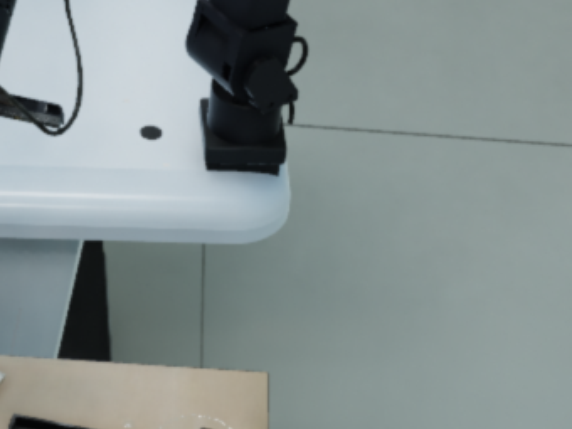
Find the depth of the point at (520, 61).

4.62 metres

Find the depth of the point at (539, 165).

4.47 metres

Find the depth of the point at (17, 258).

3.39 metres

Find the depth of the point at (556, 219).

4.40 metres

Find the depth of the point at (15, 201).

3.17 metres

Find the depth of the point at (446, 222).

4.37 metres

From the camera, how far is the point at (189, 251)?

4.29 metres

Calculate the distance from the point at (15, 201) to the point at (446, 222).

1.27 metres

